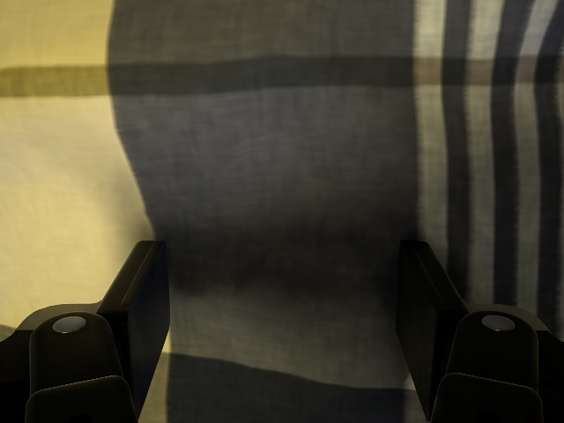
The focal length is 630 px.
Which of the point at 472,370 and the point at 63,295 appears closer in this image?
the point at 472,370

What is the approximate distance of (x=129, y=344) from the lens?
0.350ft

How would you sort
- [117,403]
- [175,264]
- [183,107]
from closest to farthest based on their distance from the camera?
[117,403], [183,107], [175,264]

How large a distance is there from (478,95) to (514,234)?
0.03 meters

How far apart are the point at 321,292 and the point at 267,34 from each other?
58mm

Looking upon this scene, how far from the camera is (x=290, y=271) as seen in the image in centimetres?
14.5

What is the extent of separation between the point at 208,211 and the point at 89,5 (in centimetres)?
4.9

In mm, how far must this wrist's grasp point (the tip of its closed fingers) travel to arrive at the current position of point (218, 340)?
27

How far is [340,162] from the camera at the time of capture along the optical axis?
0.439 ft

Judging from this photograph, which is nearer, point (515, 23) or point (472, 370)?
point (472, 370)

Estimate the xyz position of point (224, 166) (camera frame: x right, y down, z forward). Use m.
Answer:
(-0.012, -0.010, 0.135)

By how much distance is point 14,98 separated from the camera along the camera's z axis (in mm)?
131

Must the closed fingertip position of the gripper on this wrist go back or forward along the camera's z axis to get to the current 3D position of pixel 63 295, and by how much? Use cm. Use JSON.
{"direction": "forward", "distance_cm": 1.9}

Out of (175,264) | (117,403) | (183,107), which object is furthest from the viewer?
(175,264)

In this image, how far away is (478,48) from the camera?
0.13 metres

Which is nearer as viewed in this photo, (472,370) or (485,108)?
(472,370)

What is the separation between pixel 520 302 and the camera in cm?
14.0

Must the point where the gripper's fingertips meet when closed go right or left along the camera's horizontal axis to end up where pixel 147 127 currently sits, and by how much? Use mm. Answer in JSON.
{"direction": "left", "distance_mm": 28}

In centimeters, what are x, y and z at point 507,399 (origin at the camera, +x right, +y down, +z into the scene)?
(2.5, 2.1, 7.2)

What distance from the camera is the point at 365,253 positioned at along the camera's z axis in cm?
13.9

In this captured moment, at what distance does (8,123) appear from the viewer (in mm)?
135

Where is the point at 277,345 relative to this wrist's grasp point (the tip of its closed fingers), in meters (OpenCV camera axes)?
(-0.001, 0.017, 0.008)

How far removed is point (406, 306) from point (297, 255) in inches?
1.07

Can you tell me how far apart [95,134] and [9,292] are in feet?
0.21

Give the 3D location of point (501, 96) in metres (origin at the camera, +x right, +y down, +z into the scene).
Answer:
(0.047, -0.025, 0.136)

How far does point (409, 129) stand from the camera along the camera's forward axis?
0.426 ft

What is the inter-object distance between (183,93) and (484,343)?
0.238ft
